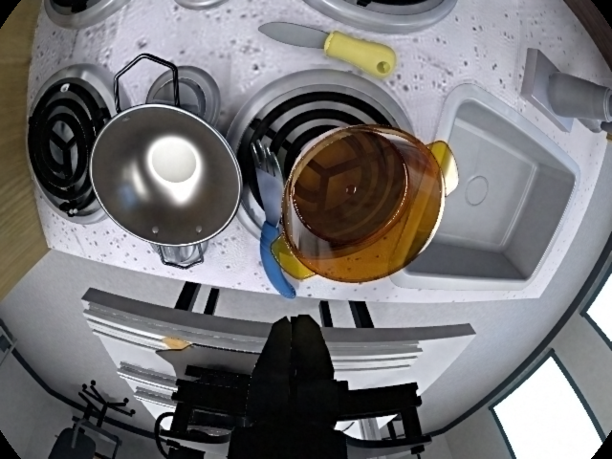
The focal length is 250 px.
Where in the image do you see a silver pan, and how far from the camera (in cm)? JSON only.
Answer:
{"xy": [159, 150], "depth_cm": 13.9}

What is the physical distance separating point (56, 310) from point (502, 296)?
2107 mm

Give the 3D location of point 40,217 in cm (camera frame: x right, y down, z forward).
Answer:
(-27.5, -1.2, 15.7)

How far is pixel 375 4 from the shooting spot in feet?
0.356

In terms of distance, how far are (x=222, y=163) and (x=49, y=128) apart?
6.07 inches

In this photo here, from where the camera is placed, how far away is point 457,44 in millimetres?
124

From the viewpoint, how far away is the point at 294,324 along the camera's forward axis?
0.108 meters

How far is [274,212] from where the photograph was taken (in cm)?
14.5

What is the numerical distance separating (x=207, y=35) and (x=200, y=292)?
3.348 feet

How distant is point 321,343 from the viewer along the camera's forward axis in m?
0.098

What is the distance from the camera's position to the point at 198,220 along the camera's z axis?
6.41 inches

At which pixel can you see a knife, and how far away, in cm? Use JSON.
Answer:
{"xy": [332, 47], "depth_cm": 11.5}

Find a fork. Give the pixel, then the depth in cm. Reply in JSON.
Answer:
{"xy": [269, 231], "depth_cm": 15.1}

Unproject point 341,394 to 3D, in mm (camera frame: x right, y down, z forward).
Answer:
(13, 61, 78)

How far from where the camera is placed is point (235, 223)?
7.08 inches

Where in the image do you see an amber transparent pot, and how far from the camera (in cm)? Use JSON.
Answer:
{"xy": [338, 231], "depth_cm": 16.5}

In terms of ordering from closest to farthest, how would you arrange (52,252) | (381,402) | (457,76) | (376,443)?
(376,443) → (381,402) → (457,76) → (52,252)

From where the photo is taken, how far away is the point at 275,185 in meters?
0.131

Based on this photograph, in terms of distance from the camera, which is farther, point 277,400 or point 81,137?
point 81,137

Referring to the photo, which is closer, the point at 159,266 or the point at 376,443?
the point at 376,443

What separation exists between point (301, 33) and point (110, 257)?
23.8 cm
